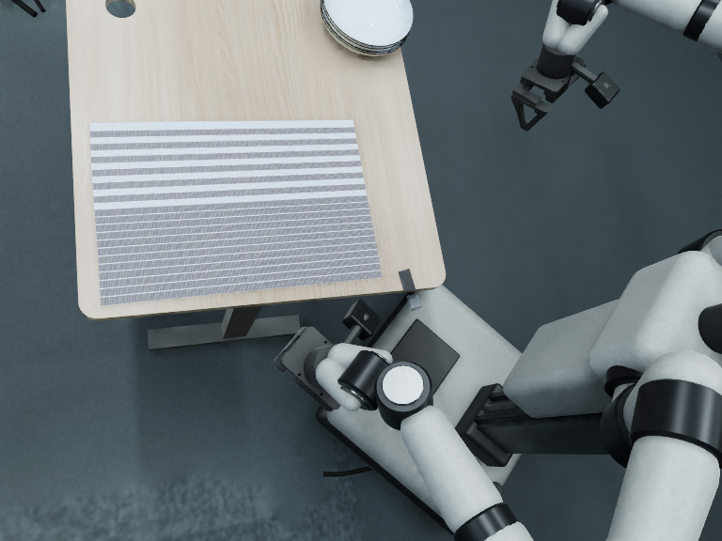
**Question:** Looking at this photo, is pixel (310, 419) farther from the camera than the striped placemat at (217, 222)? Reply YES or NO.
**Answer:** YES

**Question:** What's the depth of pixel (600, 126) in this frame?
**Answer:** 2.17 meters

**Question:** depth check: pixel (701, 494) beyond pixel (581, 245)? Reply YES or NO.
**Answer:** NO

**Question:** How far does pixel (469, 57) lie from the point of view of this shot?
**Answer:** 2.08 meters

